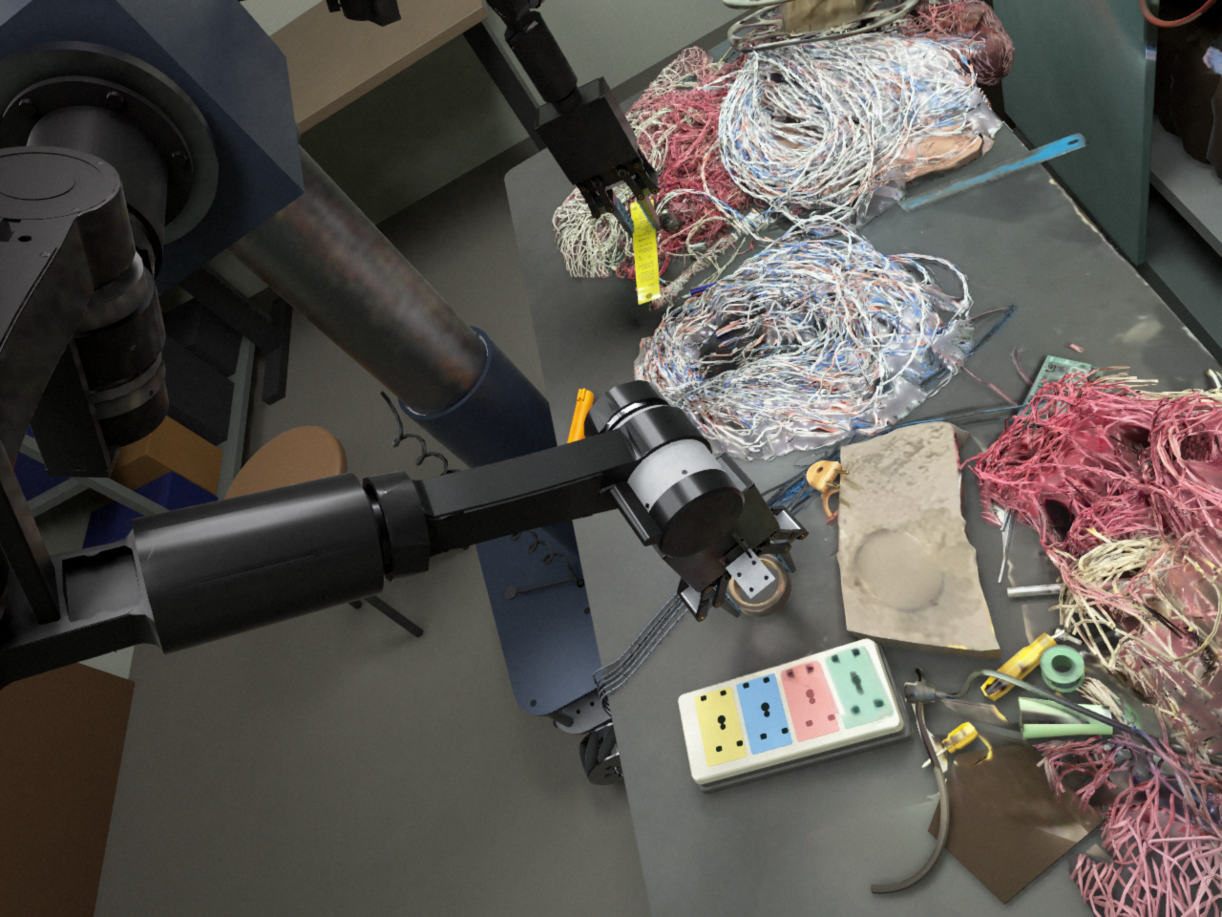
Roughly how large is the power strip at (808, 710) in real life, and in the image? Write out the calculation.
Physical size: about 20.6 cm
Endpoints: (685, 743), (898, 686)
Size in the image = sqrt((898 - 685)^2 + (743 - 686)^2) = 220 px
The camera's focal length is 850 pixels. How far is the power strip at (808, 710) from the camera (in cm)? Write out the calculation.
Distance = focal length * physical size / size in the image = 850 * 20.6 / 220 = 79.6 cm
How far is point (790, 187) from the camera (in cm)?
110.6
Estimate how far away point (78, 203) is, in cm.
46.5
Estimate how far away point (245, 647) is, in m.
2.317
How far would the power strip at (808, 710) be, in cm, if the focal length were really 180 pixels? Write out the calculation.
Distance = focal length * physical size / size in the image = 180 * 20.6 / 220 = 16.9 cm
